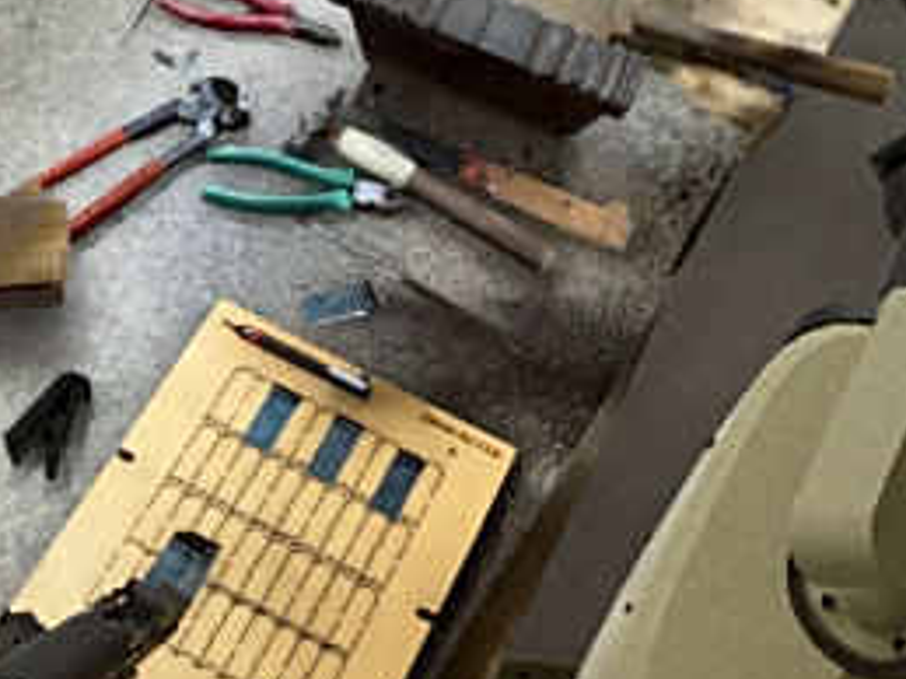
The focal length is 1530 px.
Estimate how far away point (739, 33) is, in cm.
144.5
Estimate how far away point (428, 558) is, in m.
1.07
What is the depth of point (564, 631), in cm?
211.3
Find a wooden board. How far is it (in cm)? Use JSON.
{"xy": [250, 652], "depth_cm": 101.5}
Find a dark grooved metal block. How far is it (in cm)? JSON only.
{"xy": [505, 57], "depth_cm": 121.3}
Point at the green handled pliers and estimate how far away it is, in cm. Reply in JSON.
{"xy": [383, 204], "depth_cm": 123.8}
